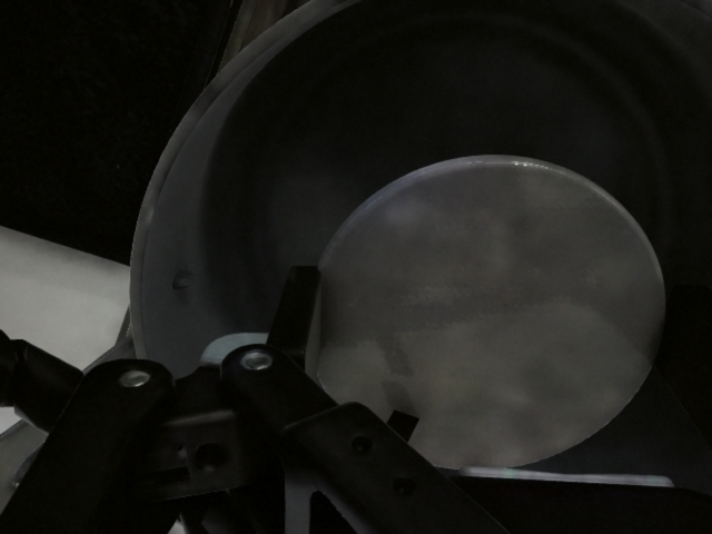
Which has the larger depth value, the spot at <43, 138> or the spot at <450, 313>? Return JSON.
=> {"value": "spot at <43, 138>"}
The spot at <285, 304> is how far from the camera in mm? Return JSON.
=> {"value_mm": 136}
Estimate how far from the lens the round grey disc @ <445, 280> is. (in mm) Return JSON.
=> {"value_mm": 147}
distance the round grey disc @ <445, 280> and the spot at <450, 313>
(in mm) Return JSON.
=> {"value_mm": 8}
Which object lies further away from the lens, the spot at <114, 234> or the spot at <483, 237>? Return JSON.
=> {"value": "spot at <114, 234>"}
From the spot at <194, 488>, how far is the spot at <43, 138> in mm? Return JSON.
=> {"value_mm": 191}
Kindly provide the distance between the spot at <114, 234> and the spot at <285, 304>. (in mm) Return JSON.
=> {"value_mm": 152}
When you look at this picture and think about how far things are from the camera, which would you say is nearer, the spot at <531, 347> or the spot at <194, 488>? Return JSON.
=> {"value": "spot at <194, 488>"}
